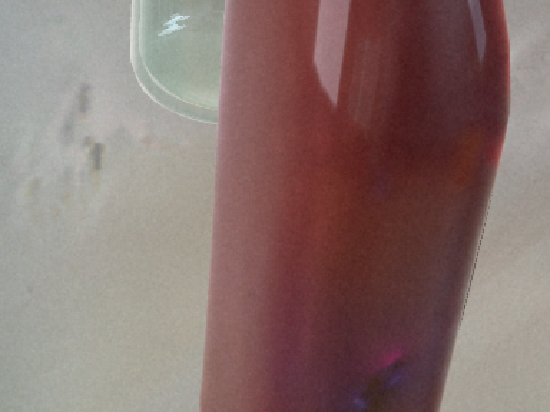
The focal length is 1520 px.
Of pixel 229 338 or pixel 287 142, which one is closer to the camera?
pixel 287 142

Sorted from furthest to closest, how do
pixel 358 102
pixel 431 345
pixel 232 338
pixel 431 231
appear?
pixel 232 338 > pixel 431 345 > pixel 431 231 > pixel 358 102

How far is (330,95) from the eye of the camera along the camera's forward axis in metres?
0.29

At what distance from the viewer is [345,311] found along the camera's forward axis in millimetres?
323

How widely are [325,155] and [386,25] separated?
0.096ft

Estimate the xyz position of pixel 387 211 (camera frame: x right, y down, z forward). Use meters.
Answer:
(0.023, 0.001, 0.305)

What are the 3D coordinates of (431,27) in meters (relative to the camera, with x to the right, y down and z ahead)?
(0.030, -0.034, 0.288)

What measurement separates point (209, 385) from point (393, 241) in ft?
0.35

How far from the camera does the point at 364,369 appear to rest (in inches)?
13.18

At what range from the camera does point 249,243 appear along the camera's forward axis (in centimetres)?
34.0

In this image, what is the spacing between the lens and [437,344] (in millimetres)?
338

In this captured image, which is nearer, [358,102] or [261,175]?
[358,102]

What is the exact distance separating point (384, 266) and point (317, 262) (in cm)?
1.4

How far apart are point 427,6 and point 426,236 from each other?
0.05m

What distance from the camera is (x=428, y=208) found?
0.31 metres

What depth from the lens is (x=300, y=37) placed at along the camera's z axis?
0.977 ft

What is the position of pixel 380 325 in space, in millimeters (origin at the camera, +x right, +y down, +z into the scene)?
(23, 26, 327)

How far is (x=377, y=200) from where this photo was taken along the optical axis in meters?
0.30

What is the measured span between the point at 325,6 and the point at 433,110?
2.9cm

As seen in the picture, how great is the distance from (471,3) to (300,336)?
85 mm

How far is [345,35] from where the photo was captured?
28.9 centimetres

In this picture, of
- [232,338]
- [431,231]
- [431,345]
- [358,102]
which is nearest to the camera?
[358,102]

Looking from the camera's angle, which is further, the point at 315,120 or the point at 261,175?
the point at 261,175
